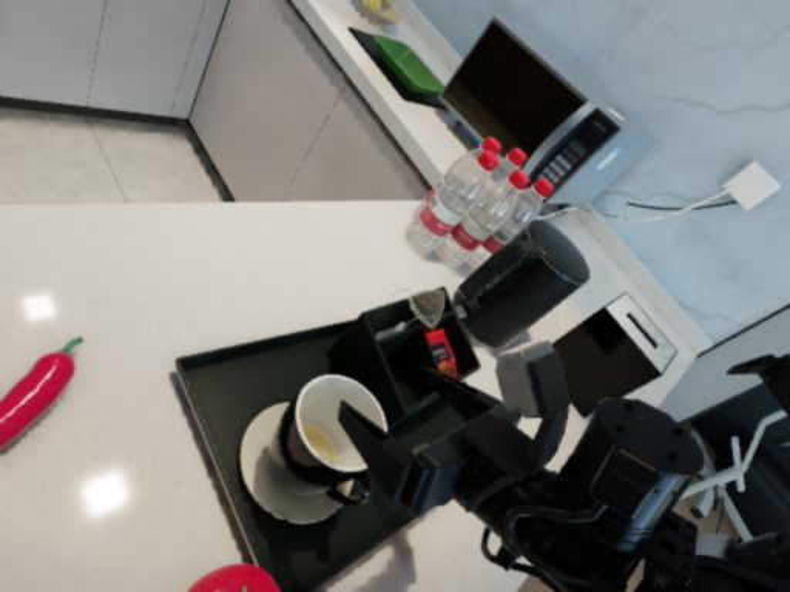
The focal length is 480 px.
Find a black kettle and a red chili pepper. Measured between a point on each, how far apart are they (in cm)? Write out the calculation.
Black kettle: at (499, 287), depth ≈ 71.3 cm
Red chili pepper: at (39, 380), depth ≈ 36.6 cm
Offset in the image plane ≈ 43.7 cm
Depth offset = 71.3 - 36.6 = 34.7 cm
Distance = √(offset in the image plane² + depth offset²) = √(43.7² + 34.7²) = 55.8 cm
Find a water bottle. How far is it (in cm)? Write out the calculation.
Position in the image: (455, 190)
Opposite edges: (411, 245), (483, 168)
Size in the image = √((483 - 411)² + (245 - 168)²) = 105 px
Real size ≈ 17.5 cm
Depth = focal length × real size / size in the image = 480 × 17.5 / 105 = 80.0 cm
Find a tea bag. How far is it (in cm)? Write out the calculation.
Position in the image: (425, 299)
Opposite edges: (426, 288), (426, 323)
Size in the image = 323 - 288 = 35 px
Real size ≈ 4.0 cm
Depth = focal length × real size / size in the image = 480 × 4.0 / 35 = 54.9 cm
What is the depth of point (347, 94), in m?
1.257
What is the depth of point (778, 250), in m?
1.166
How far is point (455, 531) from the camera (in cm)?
52.7
